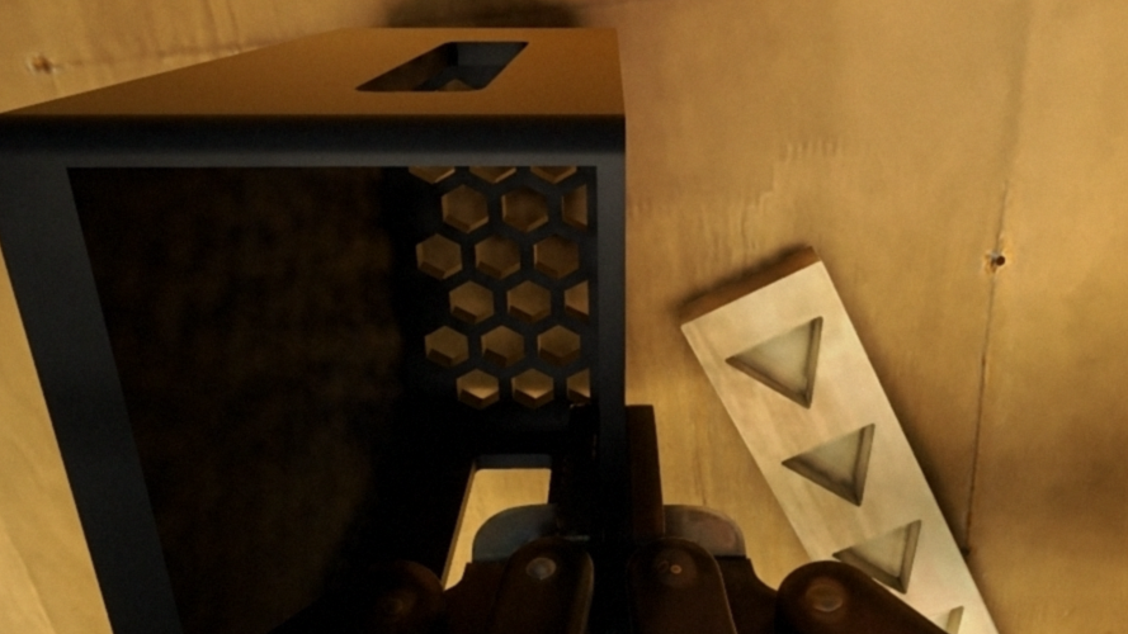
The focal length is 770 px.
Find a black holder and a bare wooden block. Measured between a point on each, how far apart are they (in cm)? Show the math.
Black holder: at (215, 481), depth ≈ 12.6 cm
Bare wooden block: at (813, 377), depth ≈ 26.8 cm
Difference across the image ≈ 13.4 cm
Depth difference = 26.8 − 12.6 = 14.2 cm
Distance = √(difference across the image² + depth difference²) = √(13.4² + 14.2²) = 19.5 cm
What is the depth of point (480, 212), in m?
0.26
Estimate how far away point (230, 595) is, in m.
0.13
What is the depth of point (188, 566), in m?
0.12
